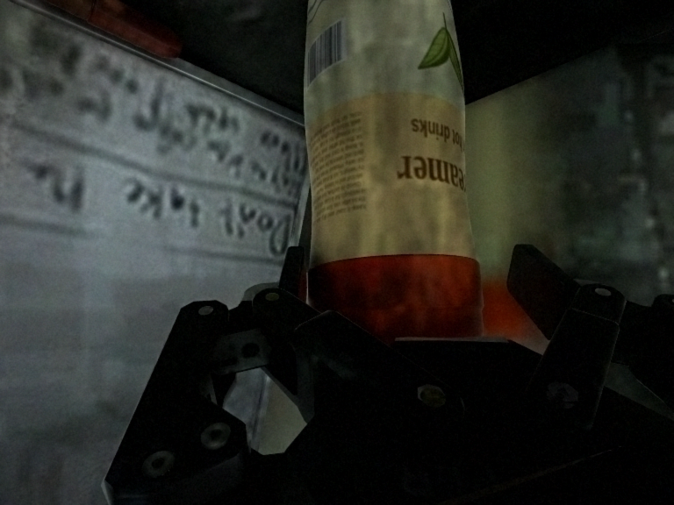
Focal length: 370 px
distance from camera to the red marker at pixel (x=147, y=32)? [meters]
Approximately 0.189 m

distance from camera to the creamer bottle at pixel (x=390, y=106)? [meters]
Approximately 0.141 m

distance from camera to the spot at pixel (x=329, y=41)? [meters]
Approximately 0.155 m

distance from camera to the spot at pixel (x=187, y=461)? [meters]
Approximately 0.065 m

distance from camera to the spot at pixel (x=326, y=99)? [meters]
Approximately 0.153 m

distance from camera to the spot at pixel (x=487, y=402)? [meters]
Approximately 0.078 m

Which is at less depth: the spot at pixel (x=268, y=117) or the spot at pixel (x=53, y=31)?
The spot at pixel (x=53, y=31)

